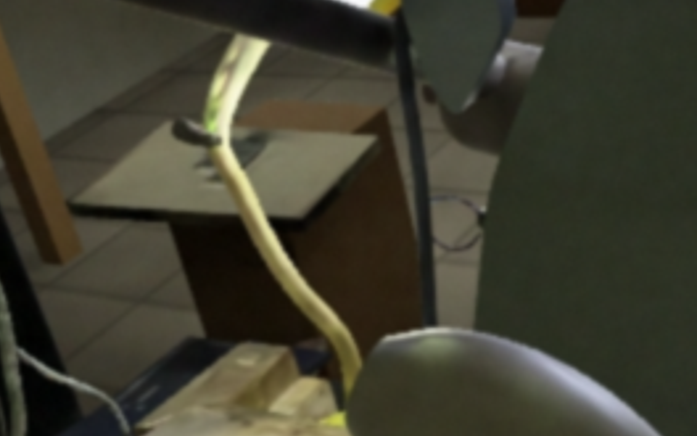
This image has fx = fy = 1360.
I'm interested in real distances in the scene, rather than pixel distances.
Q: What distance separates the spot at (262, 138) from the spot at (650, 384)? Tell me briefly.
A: approx 1231mm
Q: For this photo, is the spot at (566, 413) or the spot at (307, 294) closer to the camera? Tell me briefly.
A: Should be the spot at (566, 413).
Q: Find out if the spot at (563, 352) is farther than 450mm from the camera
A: no
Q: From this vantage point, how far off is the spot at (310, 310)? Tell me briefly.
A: That's 869mm.
